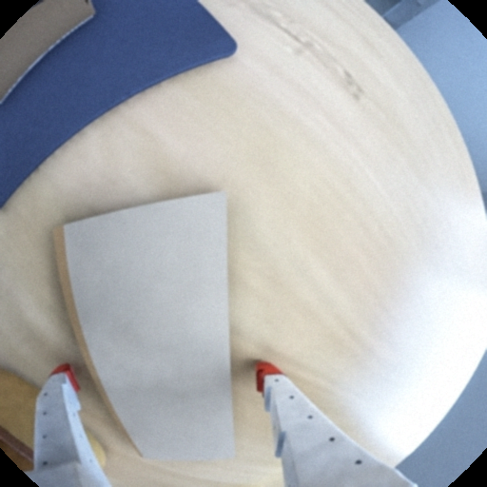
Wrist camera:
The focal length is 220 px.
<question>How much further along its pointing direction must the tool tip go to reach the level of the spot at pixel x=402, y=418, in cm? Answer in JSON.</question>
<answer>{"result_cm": 3.8}</answer>
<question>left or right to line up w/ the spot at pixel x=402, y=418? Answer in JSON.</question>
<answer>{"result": "right"}</answer>
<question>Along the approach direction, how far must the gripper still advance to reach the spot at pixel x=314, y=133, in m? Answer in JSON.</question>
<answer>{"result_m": 0.009}</answer>
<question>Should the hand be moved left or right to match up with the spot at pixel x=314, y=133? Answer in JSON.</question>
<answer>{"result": "right"}</answer>
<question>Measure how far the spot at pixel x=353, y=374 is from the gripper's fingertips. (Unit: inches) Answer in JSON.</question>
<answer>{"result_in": 3.0}</answer>
